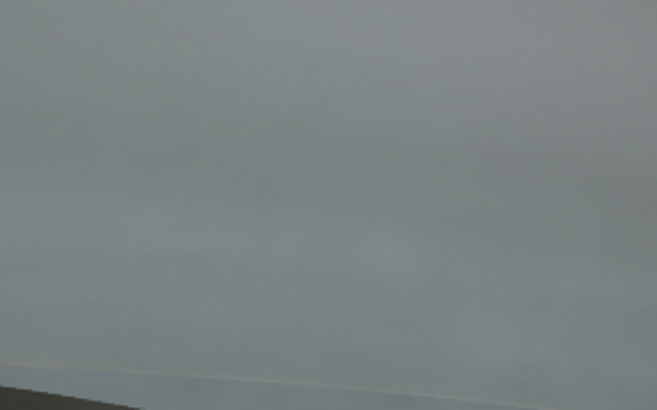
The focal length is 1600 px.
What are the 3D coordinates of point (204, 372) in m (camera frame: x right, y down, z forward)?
(-0.014, 0.019, 0.184)

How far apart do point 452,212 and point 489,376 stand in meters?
0.019

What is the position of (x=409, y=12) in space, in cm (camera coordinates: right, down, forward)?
(0.9, -2.1, 17.1)

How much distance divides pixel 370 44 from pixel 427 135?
0.55 inches

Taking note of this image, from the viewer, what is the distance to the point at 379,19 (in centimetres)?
17.1

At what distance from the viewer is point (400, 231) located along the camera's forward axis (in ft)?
0.526

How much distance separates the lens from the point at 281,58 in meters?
0.171

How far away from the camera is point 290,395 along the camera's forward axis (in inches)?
9.00

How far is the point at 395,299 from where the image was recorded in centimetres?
16.2

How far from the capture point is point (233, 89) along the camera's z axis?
0.558ft

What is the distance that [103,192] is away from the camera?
0.567ft

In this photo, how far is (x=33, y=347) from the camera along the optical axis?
18.9cm

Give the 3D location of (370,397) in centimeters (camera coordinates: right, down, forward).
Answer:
(0.6, 2.7, 22.3)

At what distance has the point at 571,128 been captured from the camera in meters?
0.157
